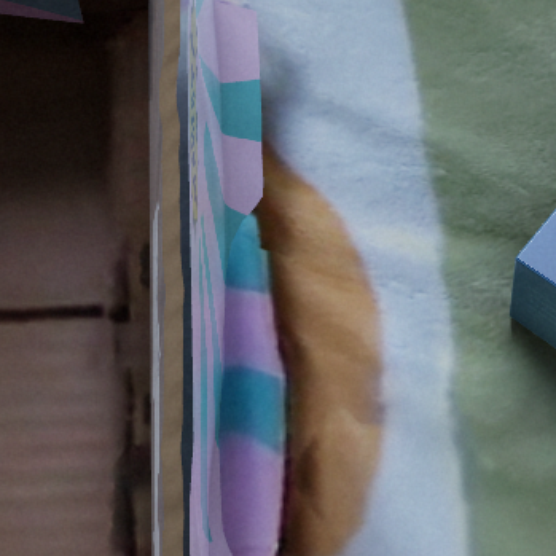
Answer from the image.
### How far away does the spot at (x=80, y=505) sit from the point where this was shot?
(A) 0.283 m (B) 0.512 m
(A)

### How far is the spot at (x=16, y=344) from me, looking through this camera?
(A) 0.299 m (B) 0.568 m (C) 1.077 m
(A)

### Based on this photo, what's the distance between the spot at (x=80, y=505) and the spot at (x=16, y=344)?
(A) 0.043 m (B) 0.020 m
(A)

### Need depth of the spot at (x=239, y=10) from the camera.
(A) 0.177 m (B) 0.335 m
(B)

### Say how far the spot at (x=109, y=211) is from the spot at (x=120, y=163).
0.014 m

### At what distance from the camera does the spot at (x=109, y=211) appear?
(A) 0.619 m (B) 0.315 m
(B)

